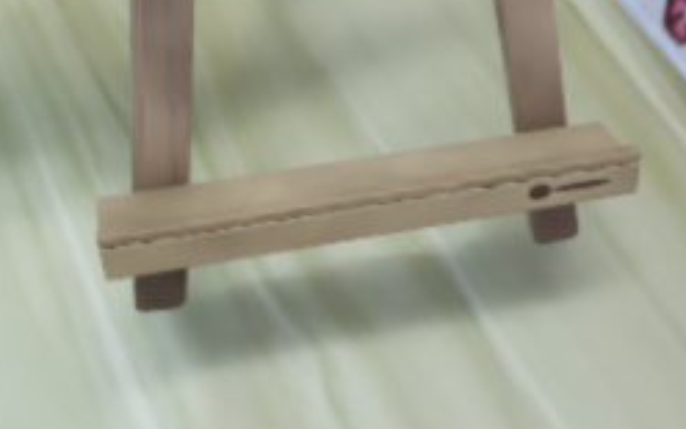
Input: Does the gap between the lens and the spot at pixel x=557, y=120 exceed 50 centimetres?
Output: nope
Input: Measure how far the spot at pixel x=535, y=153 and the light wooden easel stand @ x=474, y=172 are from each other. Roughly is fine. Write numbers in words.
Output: three centimetres
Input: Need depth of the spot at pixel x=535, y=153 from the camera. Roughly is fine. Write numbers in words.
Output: thirty-five centimetres
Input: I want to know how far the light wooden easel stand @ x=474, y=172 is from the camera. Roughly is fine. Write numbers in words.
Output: thirty-four centimetres
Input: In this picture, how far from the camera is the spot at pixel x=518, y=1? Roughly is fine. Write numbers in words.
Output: thirty-four centimetres
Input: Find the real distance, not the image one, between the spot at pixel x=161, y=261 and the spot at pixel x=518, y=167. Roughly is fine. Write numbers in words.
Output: twelve centimetres
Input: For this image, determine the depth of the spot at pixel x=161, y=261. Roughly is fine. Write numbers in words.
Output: thirty-two centimetres
